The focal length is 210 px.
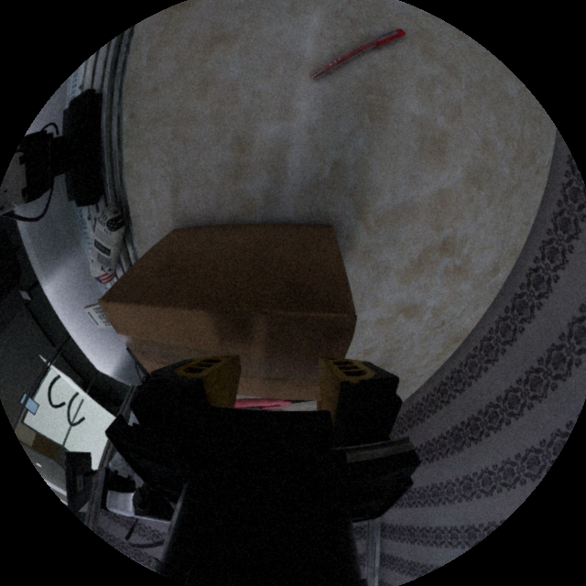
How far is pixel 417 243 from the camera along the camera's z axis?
0.871 ft

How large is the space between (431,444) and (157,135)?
2.800 ft

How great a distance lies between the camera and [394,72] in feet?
0.429

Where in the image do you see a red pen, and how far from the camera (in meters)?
(315, 74), 0.142 meters

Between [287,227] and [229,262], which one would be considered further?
[287,227]

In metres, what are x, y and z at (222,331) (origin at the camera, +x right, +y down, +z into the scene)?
(-0.051, 0.028, 0.149)

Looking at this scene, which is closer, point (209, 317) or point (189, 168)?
point (209, 317)

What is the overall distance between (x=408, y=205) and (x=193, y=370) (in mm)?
288

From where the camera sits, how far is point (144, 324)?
0.155m

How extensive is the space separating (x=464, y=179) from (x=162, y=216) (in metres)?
0.433

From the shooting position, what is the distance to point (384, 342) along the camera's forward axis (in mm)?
399

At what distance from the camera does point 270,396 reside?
21.5 centimetres

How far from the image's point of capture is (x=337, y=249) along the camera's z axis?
0.206 metres

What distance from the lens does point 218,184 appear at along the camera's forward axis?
236mm

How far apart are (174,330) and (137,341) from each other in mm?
66

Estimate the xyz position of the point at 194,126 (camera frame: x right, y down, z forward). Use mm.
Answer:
(-120, -203, 187)

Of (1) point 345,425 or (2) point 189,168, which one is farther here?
(2) point 189,168

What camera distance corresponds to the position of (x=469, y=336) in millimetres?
378
